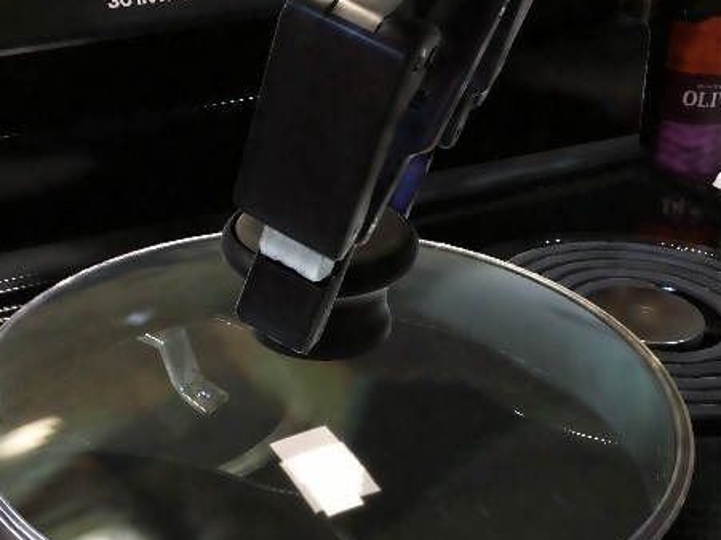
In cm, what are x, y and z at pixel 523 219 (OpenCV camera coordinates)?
(10.3, -3.2, 83.2)

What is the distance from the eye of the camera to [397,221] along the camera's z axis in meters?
0.346

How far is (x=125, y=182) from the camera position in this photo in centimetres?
72.8

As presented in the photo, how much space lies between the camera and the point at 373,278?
1.069 ft

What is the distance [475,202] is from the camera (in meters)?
0.840

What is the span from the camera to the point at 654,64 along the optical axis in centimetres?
93.2

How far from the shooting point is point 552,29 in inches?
34.69

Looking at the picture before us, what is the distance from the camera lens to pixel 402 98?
25.0 centimetres

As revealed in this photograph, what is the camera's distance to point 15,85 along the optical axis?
27.64 inches

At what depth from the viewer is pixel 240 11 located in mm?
687
